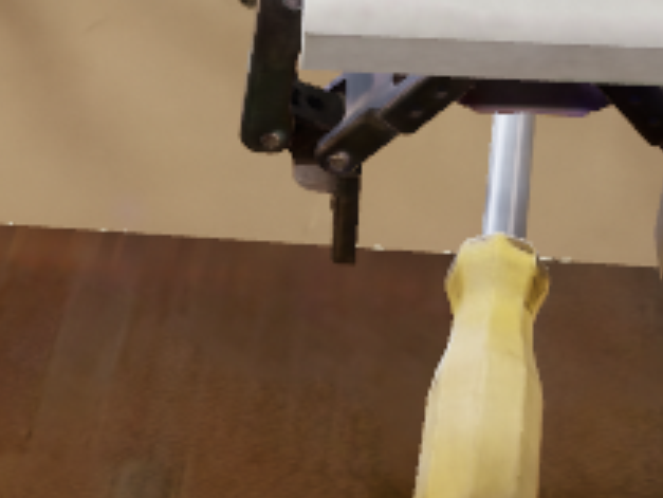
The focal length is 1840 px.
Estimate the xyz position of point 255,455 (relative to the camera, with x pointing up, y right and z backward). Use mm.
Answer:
(-185, -69, -1664)

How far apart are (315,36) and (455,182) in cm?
64.7

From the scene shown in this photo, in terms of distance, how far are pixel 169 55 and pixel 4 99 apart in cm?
10.3

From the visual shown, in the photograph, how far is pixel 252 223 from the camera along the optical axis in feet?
3.40

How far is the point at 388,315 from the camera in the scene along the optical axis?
178.4cm

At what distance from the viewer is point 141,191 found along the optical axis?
1.03 metres

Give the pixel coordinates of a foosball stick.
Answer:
[474,442]

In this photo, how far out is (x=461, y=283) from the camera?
2.098ft

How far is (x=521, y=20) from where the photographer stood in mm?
350

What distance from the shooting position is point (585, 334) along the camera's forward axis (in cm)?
175.8

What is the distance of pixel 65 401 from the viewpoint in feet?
5.64

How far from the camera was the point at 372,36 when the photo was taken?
351mm

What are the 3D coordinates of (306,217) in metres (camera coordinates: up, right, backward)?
(0.018, -0.014, -1.028)
